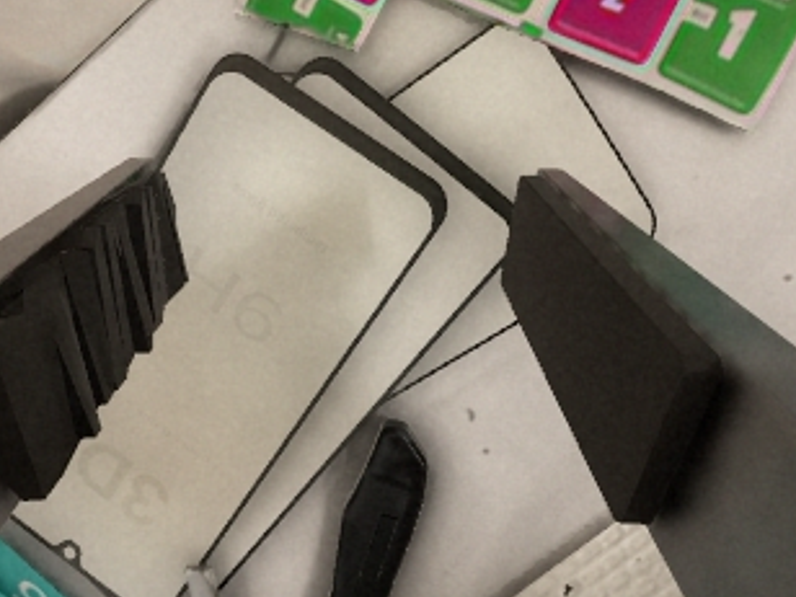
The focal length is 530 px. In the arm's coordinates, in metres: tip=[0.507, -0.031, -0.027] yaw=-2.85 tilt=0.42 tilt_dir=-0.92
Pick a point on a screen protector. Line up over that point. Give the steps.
Screen protector: pixel (458, 244)
Where the gripper would land: (377, 227)
Gap right in the image ≈ 0.020 m
Gap up in the image ≈ -0.003 m
Image right, in the arm's axes = (cos(yaw), sin(yaw)) = (cos(-2.85), sin(-2.85)) = (-0.958, -0.287)
Image up, in the arm's axes = (-sin(yaw), cos(yaw)) = (0.287, -0.958)
Move = gap right * image right + gap up * image up = 0.020 * (-0.958, -0.287) + (-0.003) * (0.287, -0.958) = (-0.020, -0.003) m
Target = tip + move = (0.507, -0.031) + (-0.020, -0.003) = (0.487, -0.034) m
Distance to move = sqrt((-0.020)^2 + (-0.003)^2) = 0.02022 m
Already lined up (within 0.02 m)? 0.02022 >= 0.02, so no
